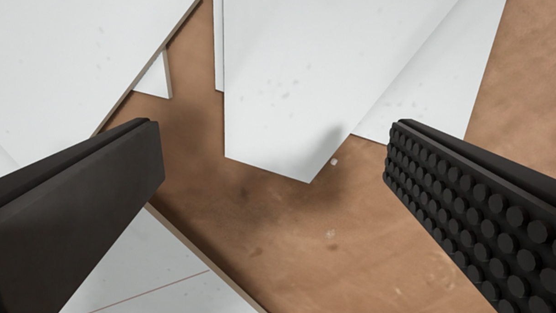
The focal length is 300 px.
the surface at (23, 149) relative to the jaws, all three axes please
A. 12 cm right, 1 cm down, 3 cm forward B. 12 cm left, 1 cm down, 3 cm forward
Answer: B
